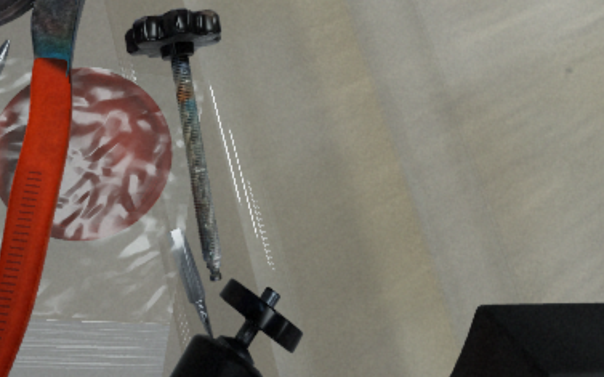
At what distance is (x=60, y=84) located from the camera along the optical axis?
134 mm

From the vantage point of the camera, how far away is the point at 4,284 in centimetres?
11.9

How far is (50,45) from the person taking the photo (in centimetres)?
13.5

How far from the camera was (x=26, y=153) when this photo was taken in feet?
0.414

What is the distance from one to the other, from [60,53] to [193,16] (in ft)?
0.157

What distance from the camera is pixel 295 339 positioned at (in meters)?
0.154

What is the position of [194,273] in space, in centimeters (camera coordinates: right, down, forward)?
(-4.1, 2.9, 16.3)

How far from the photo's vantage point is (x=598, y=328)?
0.054m

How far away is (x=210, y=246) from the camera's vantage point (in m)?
0.164

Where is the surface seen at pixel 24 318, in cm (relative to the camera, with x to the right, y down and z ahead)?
(-8.0, 3.6, 12.2)

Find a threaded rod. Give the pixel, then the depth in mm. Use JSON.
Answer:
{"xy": [154, 39], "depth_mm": 141}

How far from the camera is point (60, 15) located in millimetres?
137
